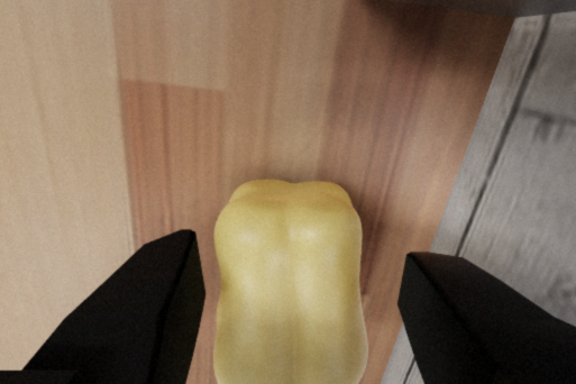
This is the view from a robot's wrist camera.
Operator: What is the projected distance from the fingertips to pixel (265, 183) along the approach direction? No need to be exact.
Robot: 0.02 meters
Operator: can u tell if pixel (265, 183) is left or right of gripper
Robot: left
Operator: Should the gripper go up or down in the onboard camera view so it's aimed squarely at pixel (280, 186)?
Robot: up
